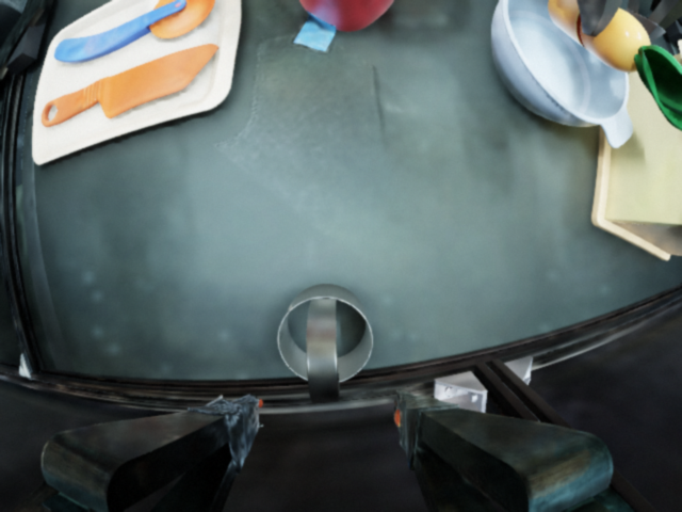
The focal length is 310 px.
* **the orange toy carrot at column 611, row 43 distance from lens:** 8.9 cm.
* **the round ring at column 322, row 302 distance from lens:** 16.1 cm.
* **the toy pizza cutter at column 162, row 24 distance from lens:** 16.6 cm.
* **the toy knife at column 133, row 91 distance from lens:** 17.3 cm.
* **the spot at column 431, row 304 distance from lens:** 20.5 cm.
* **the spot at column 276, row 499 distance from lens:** 12.1 cm.
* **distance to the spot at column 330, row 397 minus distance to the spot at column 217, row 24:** -3.9 cm.
